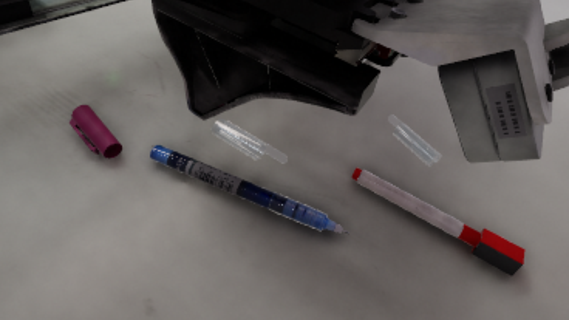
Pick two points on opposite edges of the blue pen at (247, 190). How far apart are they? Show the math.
Physical size ~ 12.4 cm
Edges: (151, 150), (349, 233)
Size in the image = sqrt((349 - 151)**2 + (233 - 150)**2) = 215 px
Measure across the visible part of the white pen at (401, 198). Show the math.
Physical size ~ 7.1 cm
Edges: (353, 173), (462, 231)
Size in the image = sqrt((462 - 353)**2 + (231 - 173)**2) = 123 px
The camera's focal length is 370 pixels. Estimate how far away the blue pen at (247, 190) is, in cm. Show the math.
Distance = focal length * physical size / size in the image = 370 * 12.4 / 215 = 21.3 cm
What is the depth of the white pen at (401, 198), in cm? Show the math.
Distance = focal length * physical size / size in the image = 370 * 7.1 / 123 = 21.4 cm
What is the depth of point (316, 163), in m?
0.247
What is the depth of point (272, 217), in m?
0.209
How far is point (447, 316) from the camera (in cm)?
18.4
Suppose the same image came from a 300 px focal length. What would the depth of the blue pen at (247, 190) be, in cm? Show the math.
Distance = focal length * physical size / size in the image = 300 * 12.4 / 215 = 17.3 cm
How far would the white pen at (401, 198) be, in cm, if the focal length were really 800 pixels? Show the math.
Distance = focal length * physical size / size in the image = 800 * 7.1 / 123 = 46.2 cm
